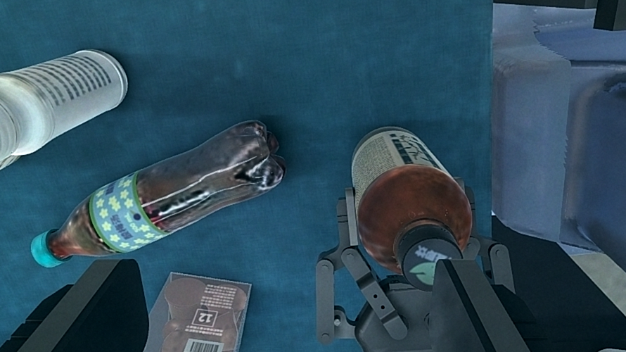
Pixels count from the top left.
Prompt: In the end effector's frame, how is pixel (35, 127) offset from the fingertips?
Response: 16.0 centimetres left; 1.4 centimetres down; 18.0 centimetres forward

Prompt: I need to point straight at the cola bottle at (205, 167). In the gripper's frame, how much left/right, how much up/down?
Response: 8.3 centimetres left; 6.8 centimetres down

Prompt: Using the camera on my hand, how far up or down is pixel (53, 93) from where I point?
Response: 0.1 centimetres up

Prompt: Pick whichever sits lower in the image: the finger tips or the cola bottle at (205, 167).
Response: The finger tips

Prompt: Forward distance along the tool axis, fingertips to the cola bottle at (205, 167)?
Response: Roughly 25.3 centimetres

